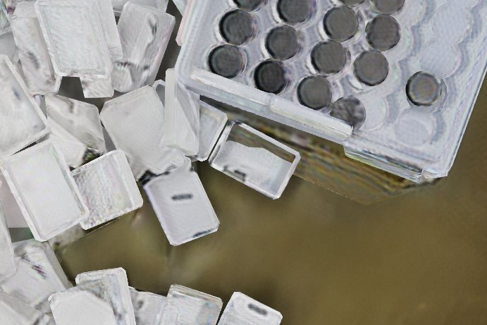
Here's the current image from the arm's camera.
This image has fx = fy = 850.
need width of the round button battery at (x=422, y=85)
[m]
approx. 0.011 m
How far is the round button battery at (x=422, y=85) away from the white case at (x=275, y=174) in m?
approx. 0.061 m
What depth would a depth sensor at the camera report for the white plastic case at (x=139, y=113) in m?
approx. 0.268 m
